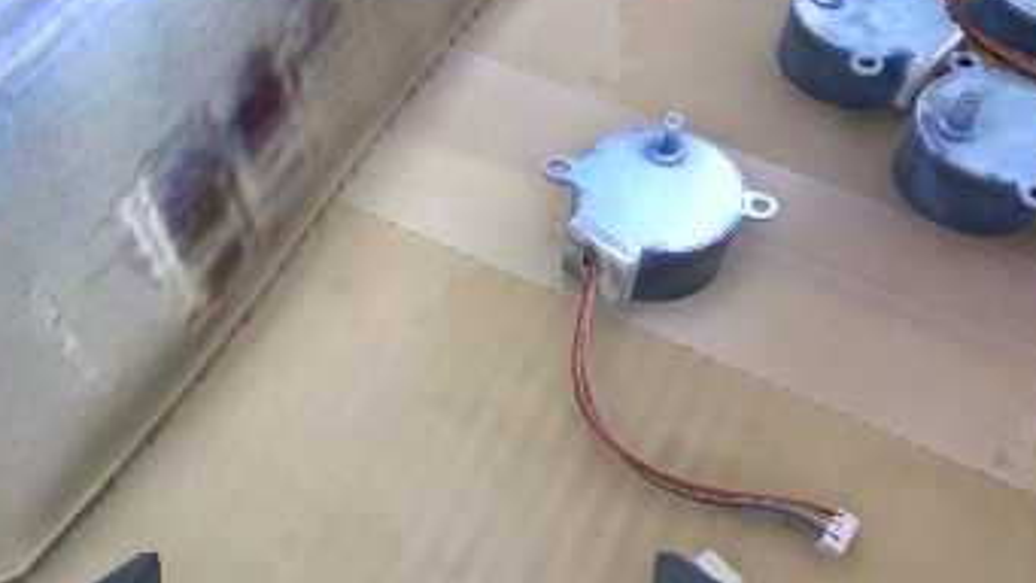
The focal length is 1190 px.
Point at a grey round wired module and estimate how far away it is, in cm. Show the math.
Position in the image: (675, 226)
Opposite edges: (565, 244), (744, 182)
Span in the image = √((744 − 565)² + (244 − 182)²) = 189 px
Real span ≈ 4.1 cm
Depth = focal length × real span / span in the image = 1190 × 4.1 / 189 = 25.8 cm
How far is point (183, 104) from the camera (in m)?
0.217
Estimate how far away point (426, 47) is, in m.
0.293
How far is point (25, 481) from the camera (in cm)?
21.1
